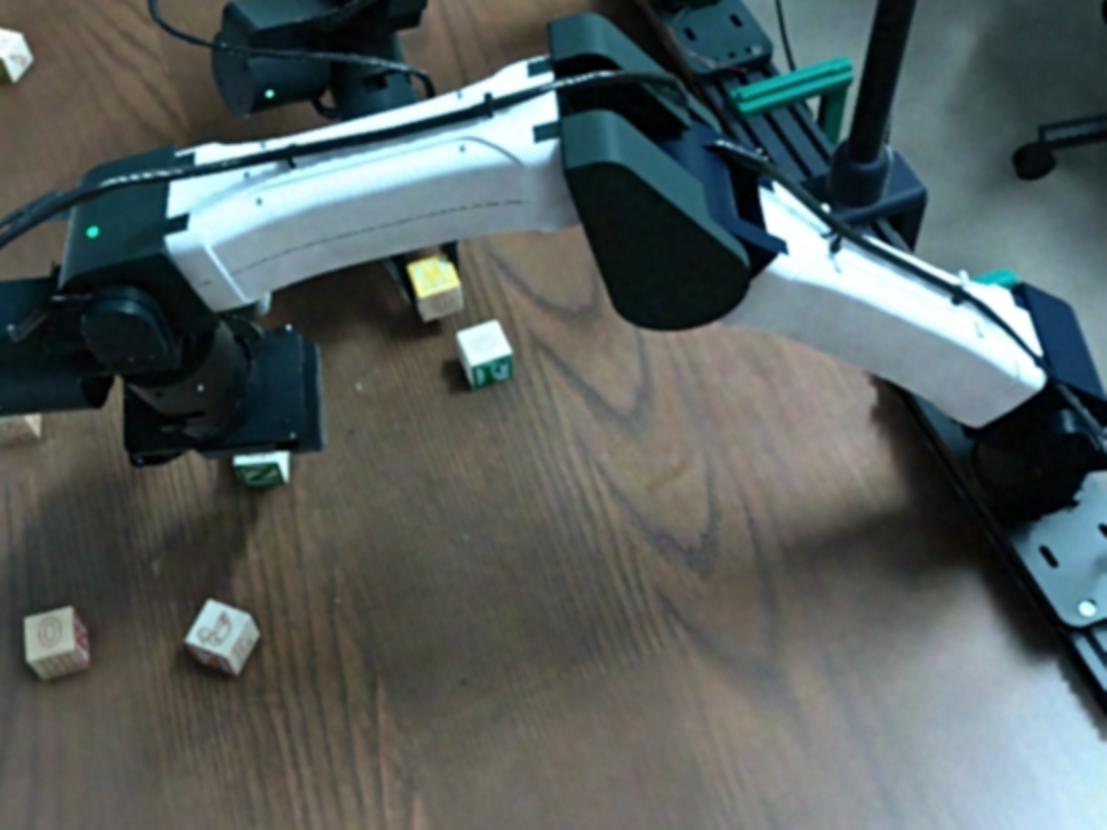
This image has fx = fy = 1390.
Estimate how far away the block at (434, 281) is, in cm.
96.8
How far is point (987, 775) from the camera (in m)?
0.79
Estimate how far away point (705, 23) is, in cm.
111.1
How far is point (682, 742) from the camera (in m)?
0.81
